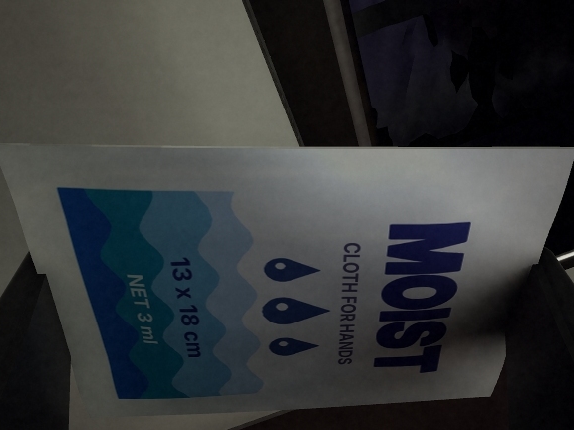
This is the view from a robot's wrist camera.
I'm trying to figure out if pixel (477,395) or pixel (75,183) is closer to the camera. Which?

Pixel (75,183)

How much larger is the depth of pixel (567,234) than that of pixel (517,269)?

About 26.0 centimeters

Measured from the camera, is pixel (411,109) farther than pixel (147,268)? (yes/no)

Yes

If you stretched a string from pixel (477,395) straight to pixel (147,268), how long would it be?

About 5.4 centimeters

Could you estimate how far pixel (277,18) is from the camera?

About 14.6 centimeters

